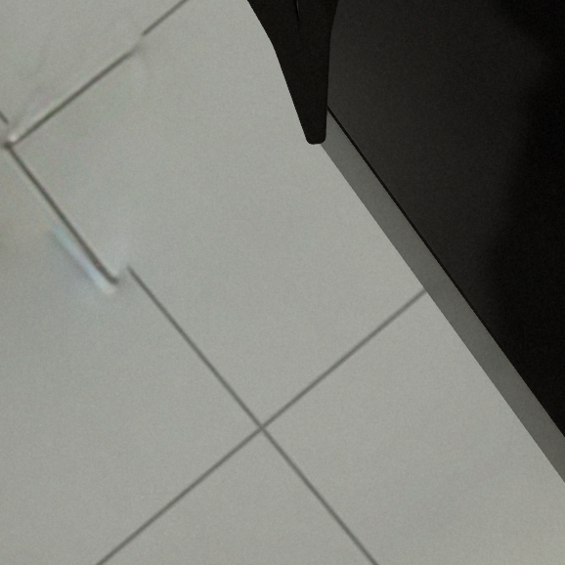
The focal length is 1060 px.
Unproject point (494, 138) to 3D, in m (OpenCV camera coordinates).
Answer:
(0.179, -0.122, 0.891)

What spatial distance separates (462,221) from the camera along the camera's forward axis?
34.83 inches

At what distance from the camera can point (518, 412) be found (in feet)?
3.382

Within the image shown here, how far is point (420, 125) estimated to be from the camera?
897 millimetres

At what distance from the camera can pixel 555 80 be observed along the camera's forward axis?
892mm

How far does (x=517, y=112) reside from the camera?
0.892m

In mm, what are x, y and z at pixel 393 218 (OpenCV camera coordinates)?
(101, -58, 964)

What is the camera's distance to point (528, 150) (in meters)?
0.887

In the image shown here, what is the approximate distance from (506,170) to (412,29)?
145mm

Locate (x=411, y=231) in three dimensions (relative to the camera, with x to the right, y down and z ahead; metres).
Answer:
(0.111, -0.044, 0.913)

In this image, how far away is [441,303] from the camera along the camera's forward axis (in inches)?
40.96

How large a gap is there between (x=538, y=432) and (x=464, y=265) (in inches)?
8.51

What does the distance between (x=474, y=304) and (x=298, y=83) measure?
1.991ft

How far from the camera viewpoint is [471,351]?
1.064 meters

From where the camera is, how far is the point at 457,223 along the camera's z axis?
88.5 centimetres
